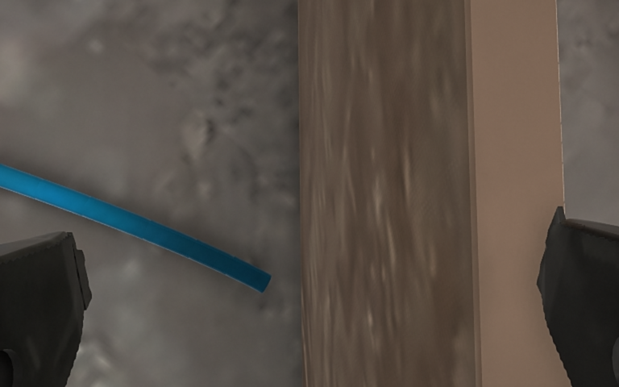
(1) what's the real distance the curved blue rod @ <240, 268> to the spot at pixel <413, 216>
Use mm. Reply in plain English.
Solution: It's about 137 mm.
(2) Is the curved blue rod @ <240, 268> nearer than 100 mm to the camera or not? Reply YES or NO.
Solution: NO
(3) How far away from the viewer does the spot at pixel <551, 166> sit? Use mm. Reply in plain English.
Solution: Close to 97 mm.
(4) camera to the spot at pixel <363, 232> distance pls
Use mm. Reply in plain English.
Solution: Around 155 mm.
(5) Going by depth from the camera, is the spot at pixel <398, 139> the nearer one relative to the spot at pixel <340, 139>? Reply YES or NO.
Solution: YES
